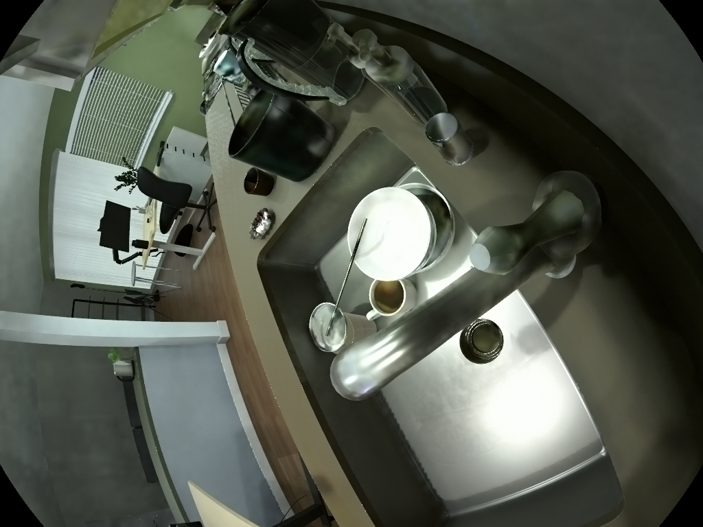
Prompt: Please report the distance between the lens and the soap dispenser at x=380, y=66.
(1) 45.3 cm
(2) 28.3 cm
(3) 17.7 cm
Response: 2

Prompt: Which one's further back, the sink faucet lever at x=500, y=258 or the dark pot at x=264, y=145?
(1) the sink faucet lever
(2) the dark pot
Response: 2

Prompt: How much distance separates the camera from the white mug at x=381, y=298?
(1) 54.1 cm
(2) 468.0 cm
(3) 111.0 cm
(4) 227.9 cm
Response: 1

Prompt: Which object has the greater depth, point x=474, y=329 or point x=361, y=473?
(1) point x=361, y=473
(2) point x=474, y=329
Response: 2

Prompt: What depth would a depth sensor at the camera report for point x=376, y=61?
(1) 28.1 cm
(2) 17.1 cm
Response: 1

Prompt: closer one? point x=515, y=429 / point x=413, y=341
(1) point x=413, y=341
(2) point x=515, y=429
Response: 1

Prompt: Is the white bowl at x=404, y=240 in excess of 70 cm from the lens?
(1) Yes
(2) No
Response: 2

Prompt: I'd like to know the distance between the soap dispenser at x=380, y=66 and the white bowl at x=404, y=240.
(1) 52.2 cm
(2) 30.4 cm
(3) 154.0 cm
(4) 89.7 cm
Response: 2

